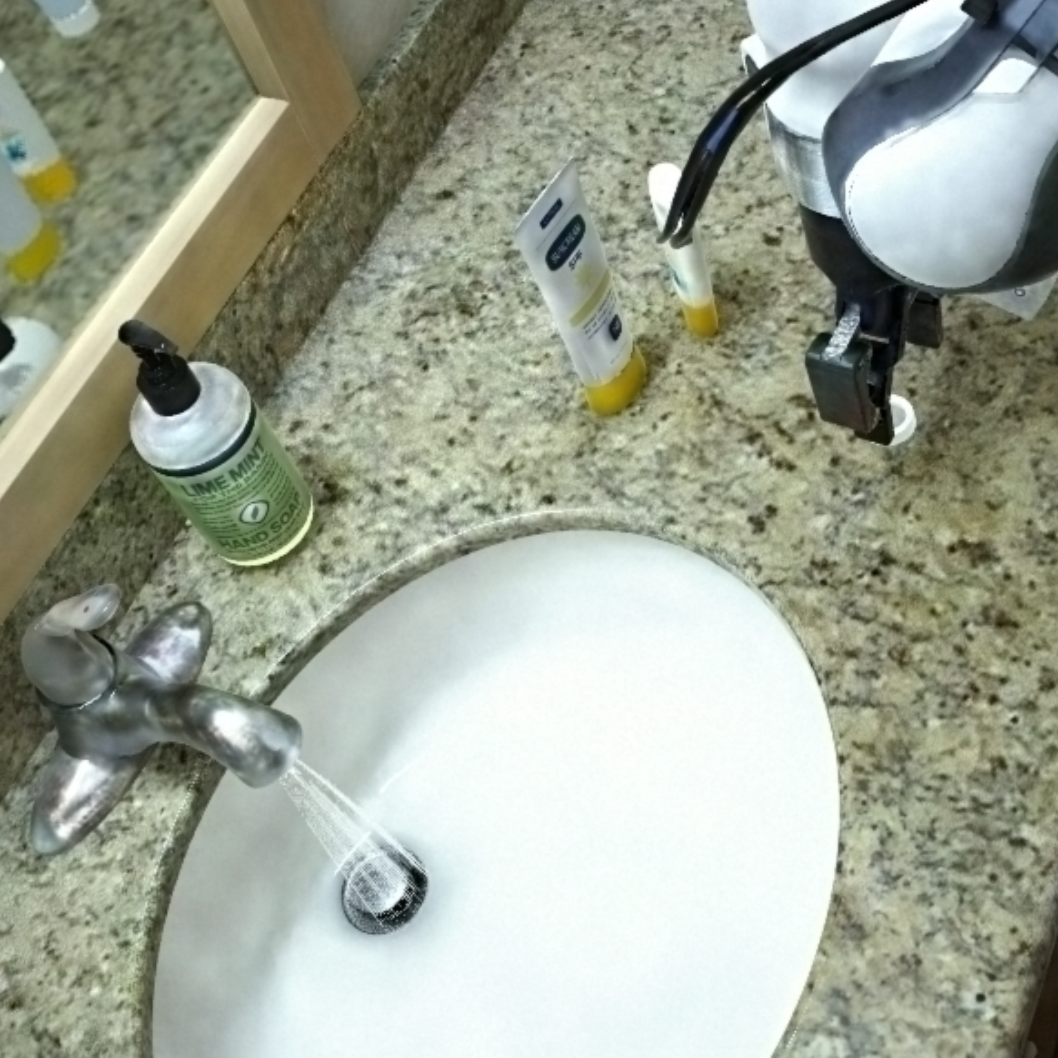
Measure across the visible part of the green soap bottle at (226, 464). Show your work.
Real size ≈ 6.5 cm
Edges: (174, 497), (274, 434)
Size in pixels = √((274 − 174)² + (497 − 434)²) = 118 px
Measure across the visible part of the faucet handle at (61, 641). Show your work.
Real size ≈ 4.1 cm
Edges: (21, 638), (103, 645)
Size in pixels = √((103 − 21)² + (645 − 638)²) = 82 px
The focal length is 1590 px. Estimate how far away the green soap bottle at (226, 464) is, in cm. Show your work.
Distance = focal length × real size / size in pixels = 1590 × 6.5 / 118 = 87.6 cm
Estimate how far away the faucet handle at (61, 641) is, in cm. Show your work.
Distance = focal length × real size / size in pixels = 1590 × 4.1 / 82 = 79.5 cm
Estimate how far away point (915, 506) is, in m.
0.872
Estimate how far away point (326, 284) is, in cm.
105.5
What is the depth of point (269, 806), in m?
0.978
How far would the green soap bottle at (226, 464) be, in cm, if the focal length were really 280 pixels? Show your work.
Distance = focal length × real size / size in pixels = 280 × 6.5 / 118 = 15.4 cm
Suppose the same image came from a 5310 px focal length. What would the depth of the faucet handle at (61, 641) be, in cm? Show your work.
Distance = focal length × real size / size in pixels = 5310 × 4.1 / 82 = 265.5 cm
